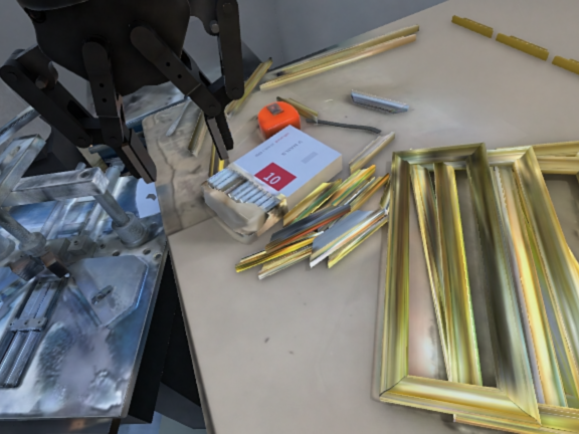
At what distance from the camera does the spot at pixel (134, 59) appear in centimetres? Around 18.9 cm.
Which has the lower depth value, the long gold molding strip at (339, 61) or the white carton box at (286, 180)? Looks like the white carton box.
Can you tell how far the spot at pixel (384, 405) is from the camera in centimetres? About 31.8 cm from the camera.
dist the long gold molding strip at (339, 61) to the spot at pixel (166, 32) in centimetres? I get 61.0 cm.
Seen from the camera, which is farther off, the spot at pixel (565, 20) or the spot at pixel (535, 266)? I'd go with the spot at pixel (565, 20).
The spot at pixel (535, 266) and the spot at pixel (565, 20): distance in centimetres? Looks like 62.7 cm.
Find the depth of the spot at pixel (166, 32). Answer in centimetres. 18.4 cm, roughly.
